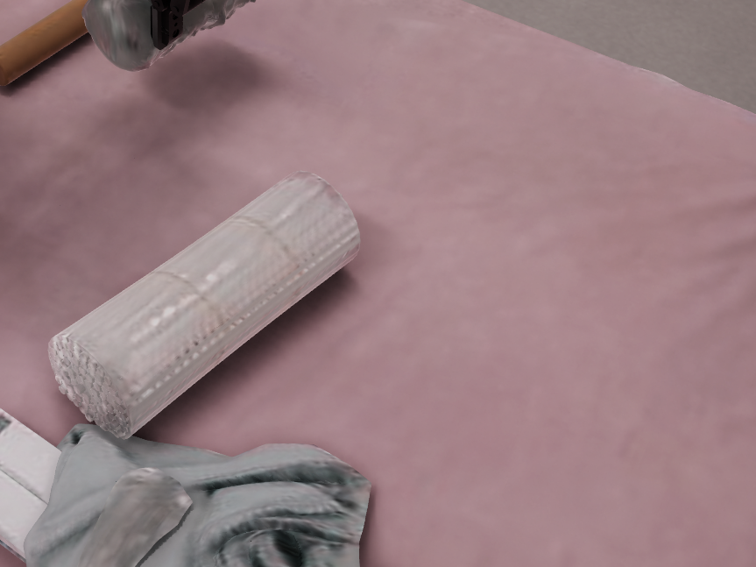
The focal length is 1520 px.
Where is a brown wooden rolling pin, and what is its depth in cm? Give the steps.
Location: (55, 32)
Endpoints: (30, 26), (49, 56)
Apparent size = √((49 - 30)² + (56 - 26)²) = 36 px
Physical size ≈ 2.6 cm
Depth = focal length · physical size / apparent size = 1520 · 2.6 / 36 = 109.8 cm
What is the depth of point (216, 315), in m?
0.961
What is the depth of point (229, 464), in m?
0.947
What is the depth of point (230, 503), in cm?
89.6
